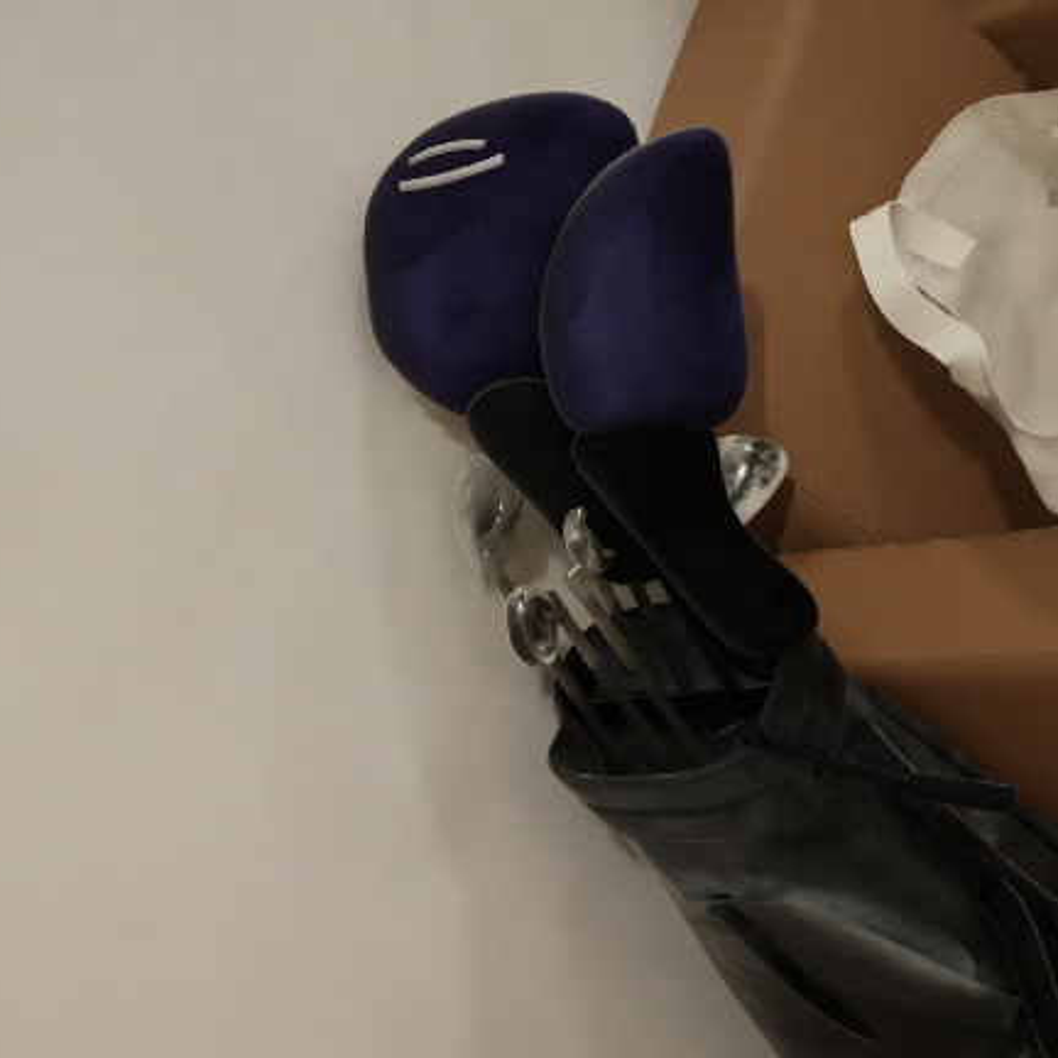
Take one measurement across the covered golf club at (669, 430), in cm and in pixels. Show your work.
True size ≈ 28.3 cm
Endpoints: (616, 159), (708, 629)
Size in pixels = √((708 − 616)² + (629 − 159)²) = 479 px
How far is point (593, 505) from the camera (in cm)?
82.2
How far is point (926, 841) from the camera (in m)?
0.872
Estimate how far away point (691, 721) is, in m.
0.903
